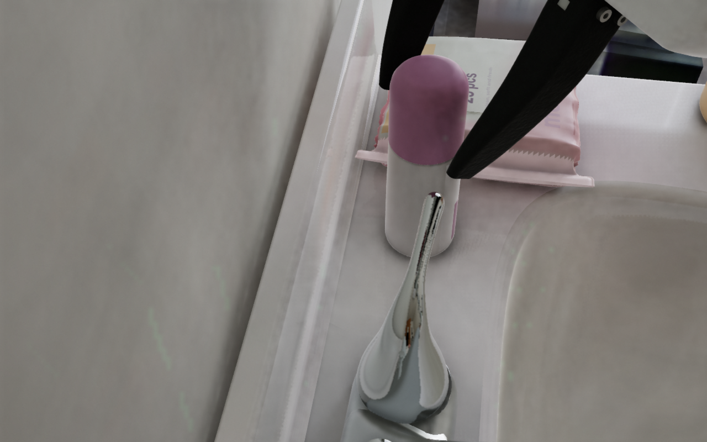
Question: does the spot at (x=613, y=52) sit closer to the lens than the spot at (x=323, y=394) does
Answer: no

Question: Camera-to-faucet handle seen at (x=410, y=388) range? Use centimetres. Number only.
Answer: 33.0

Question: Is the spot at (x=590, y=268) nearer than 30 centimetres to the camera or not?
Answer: no

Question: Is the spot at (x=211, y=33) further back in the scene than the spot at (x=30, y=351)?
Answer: yes

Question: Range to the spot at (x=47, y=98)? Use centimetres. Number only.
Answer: 15.6

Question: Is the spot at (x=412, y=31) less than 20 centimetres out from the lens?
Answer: no

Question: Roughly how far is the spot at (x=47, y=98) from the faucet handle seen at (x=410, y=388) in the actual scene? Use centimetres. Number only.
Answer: 21.6

